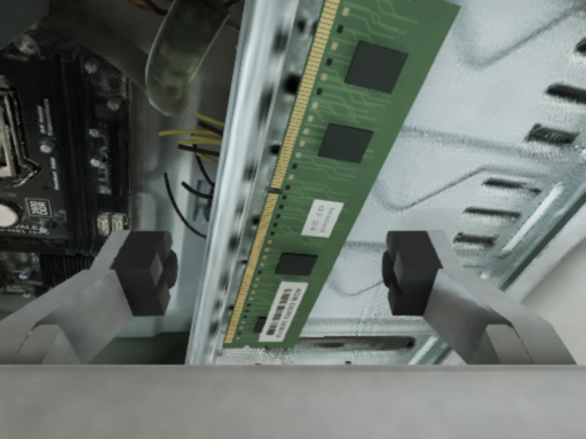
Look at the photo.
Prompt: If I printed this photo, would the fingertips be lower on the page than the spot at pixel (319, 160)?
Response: Yes.

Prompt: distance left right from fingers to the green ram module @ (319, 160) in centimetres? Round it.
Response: About 1cm right, I think.

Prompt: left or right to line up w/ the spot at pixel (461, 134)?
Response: For the spot at pixel (461, 134), it's right.

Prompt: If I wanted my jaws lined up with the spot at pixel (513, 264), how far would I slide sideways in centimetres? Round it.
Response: About 9cm right, I think.

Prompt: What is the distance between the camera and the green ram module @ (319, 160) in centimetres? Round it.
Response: Approximately 10cm.

